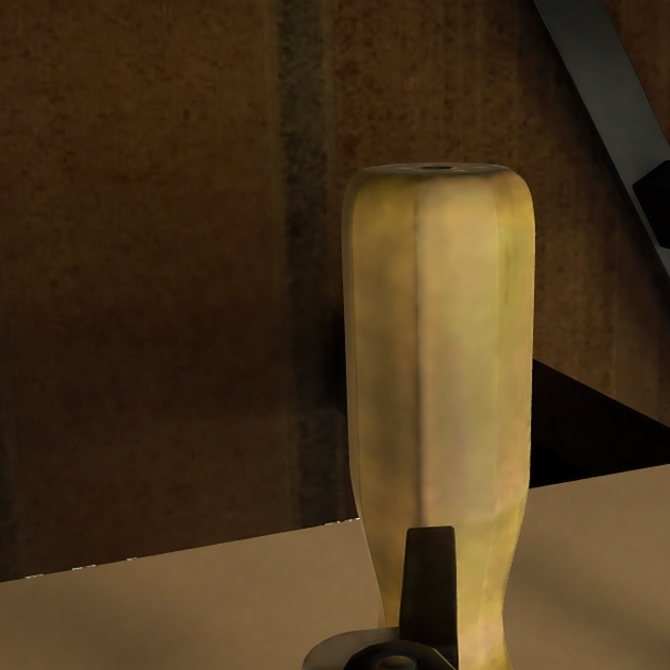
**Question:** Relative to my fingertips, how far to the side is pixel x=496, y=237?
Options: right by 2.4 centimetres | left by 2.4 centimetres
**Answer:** left by 2.4 centimetres

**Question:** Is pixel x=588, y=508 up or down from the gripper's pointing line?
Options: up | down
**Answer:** down

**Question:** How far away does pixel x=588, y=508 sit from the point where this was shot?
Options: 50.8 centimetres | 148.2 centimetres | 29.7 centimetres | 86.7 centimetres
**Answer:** 50.8 centimetres

